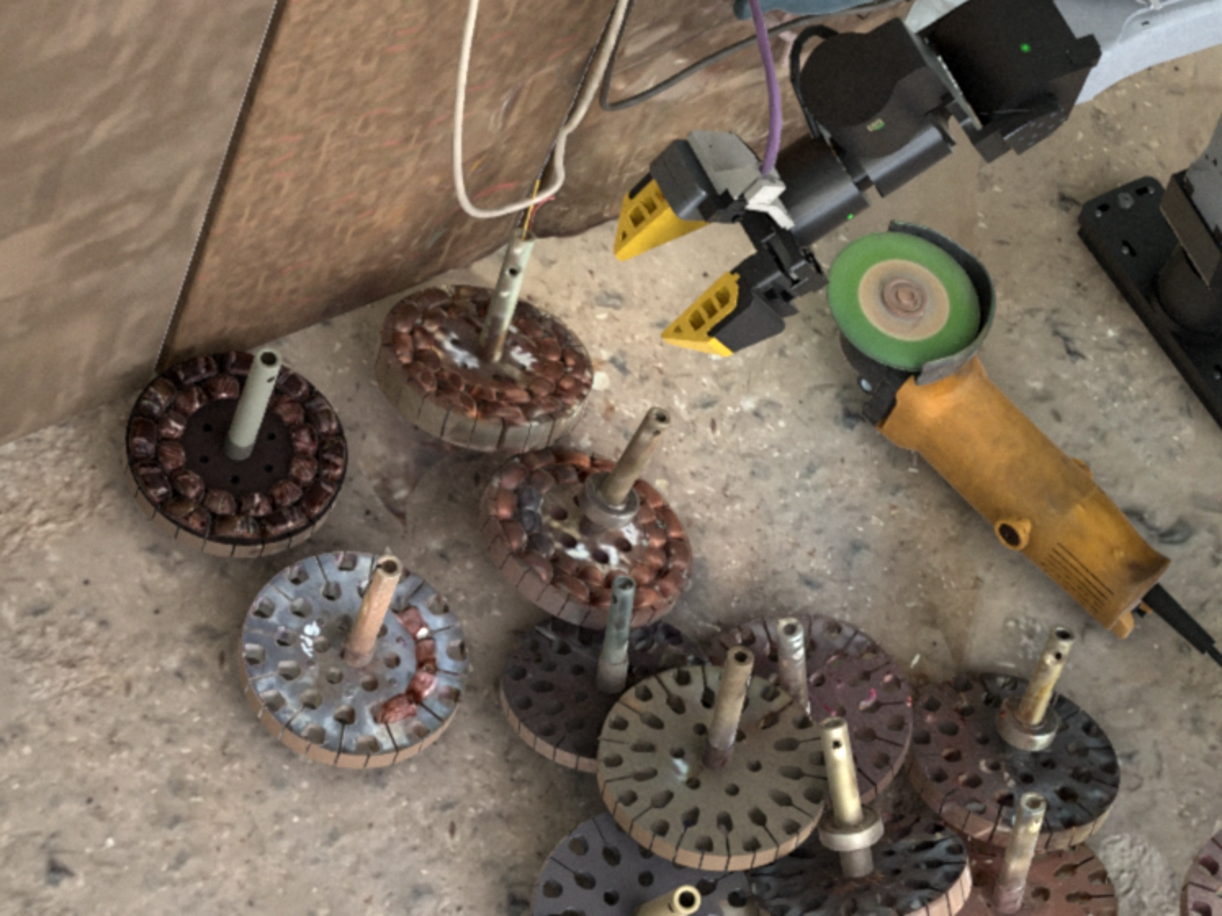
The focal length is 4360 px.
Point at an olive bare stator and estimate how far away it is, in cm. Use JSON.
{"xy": [768, 790], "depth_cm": 260.5}
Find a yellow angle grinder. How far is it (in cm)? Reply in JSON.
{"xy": [1018, 476], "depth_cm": 281.3}
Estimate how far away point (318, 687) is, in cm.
261.2
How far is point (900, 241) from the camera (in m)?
2.854
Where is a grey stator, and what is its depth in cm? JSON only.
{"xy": [416, 633], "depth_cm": 265.2}
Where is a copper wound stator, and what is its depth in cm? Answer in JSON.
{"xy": [539, 378], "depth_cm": 275.6}
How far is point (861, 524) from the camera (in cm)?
283.0
